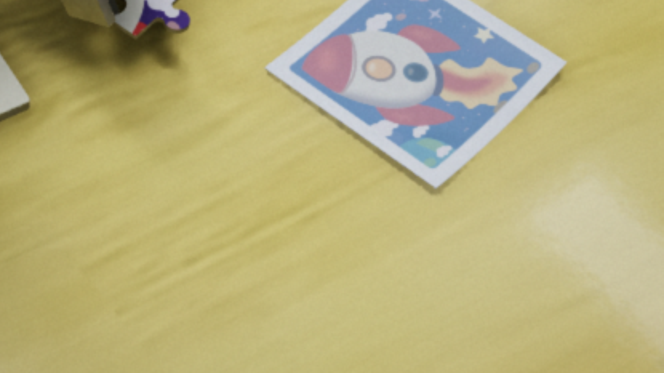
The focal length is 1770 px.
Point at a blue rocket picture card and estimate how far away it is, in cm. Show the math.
Location: (404, 56)
Edges: (336, 9), (505, 128)
Size in the image = sqrt((505 - 336)**2 + (128 - 9)**2) = 207 px
True size ~ 7.6 cm
Distance = focal length * true size / size in the image = 1770 * 7.6 / 207 = 65.0 cm
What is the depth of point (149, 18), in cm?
61.0
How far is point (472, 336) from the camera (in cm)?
56.5
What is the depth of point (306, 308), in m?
0.57
